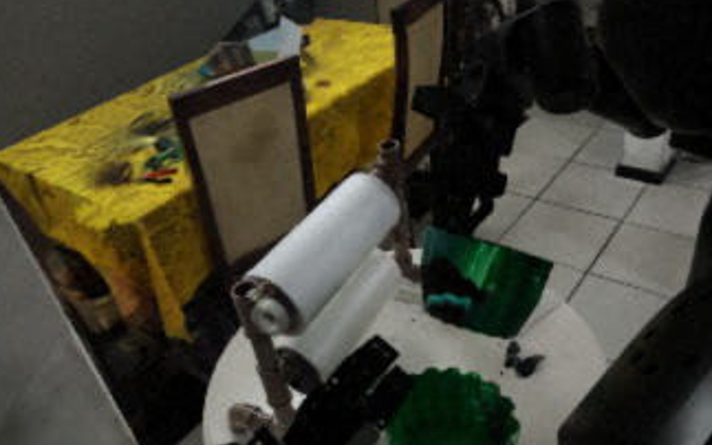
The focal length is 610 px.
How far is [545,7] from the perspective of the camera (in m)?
0.754

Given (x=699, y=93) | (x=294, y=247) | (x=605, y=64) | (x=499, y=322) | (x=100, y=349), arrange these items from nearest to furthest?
1. (x=699, y=93)
2. (x=605, y=64)
3. (x=499, y=322)
4. (x=294, y=247)
5. (x=100, y=349)

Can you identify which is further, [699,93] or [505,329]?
[505,329]

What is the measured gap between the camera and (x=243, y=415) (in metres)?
0.843

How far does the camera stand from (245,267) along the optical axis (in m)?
2.027

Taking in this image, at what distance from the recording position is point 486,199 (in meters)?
0.751

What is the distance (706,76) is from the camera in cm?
35.0

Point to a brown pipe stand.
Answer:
(270, 362)

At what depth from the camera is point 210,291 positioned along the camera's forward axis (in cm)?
216.9

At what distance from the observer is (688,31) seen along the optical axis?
343 millimetres

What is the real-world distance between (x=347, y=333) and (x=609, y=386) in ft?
1.860

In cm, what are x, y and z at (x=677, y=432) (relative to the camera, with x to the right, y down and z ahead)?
(12.0, 7.8, 22.3)

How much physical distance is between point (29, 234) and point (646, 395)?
166.0cm

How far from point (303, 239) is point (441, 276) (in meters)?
0.184

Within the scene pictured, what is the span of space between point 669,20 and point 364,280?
592 millimetres

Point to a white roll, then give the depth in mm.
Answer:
(309, 280), 736 mm

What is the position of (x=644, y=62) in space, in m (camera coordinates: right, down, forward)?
(0.174, -0.096, 0.367)

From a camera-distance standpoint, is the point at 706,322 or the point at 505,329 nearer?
the point at 706,322

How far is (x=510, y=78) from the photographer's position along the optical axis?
759mm
